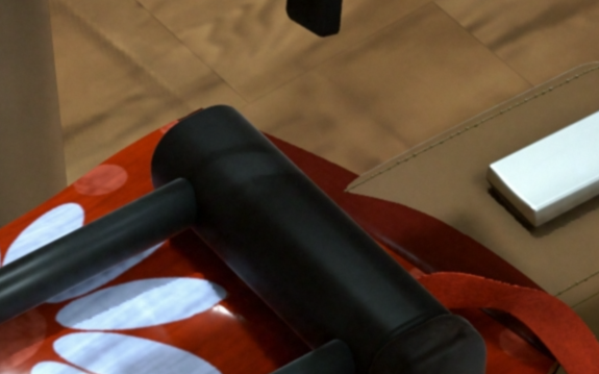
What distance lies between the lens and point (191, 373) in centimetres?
119.3

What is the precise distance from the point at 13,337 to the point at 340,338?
0.396 ft

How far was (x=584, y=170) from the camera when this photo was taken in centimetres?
126.7

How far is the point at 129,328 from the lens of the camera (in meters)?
1.207

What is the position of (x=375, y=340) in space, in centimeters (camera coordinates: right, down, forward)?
(2.6, 5.2, 115.7)

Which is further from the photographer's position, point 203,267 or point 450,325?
point 203,267

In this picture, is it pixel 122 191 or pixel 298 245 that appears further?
pixel 122 191

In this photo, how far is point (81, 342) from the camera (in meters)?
1.201

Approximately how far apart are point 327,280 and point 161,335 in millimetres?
68

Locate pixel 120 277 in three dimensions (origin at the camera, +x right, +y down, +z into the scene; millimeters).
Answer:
(-64, 33, 1225)

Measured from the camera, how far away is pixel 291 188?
120.9cm

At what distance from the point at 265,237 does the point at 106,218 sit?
0.059 meters

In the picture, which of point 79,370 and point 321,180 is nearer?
point 79,370

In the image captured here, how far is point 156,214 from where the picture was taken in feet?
3.989

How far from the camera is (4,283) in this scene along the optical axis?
46.94 inches

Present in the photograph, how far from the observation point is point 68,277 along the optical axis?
1.202m

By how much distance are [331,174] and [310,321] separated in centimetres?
11.5

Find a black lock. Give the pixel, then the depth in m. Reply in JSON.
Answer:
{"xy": [244, 218], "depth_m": 1.204}
